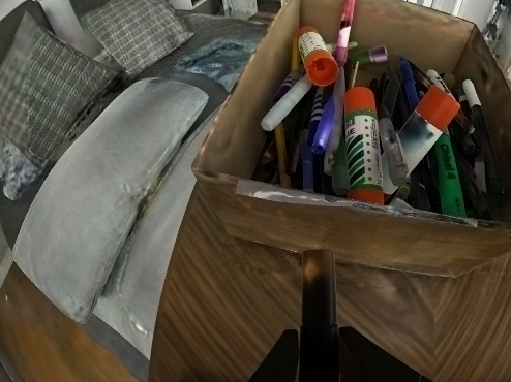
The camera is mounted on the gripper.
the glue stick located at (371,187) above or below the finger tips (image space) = above
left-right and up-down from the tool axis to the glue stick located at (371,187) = 48 millimeters right; 38 millimeters up
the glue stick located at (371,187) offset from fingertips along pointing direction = 98 millimeters
